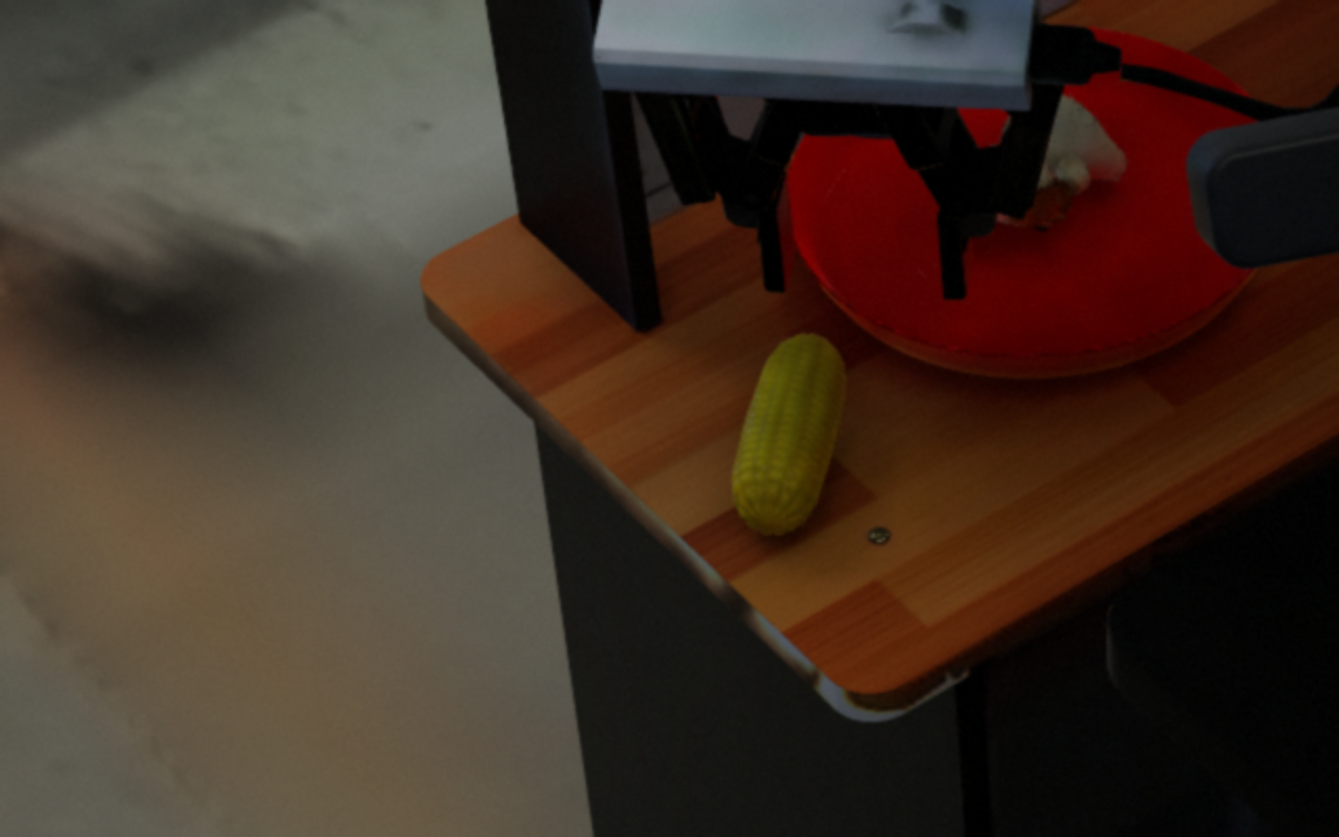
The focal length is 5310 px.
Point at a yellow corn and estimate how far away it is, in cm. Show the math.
Position in the image: (812, 392)
Opposite edges: (745, 422), (834, 446)
Apparent size = sqrt((834 - 745)^2 + (446 - 422)^2) = 92 px
Actual size ≈ 3.2 cm
Distance = focal length * actual size / apparent size = 5310 * 3.2 / 92 = 184.7 cm
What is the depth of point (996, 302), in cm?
190.8
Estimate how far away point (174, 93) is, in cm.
294.6
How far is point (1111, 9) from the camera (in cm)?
202.9
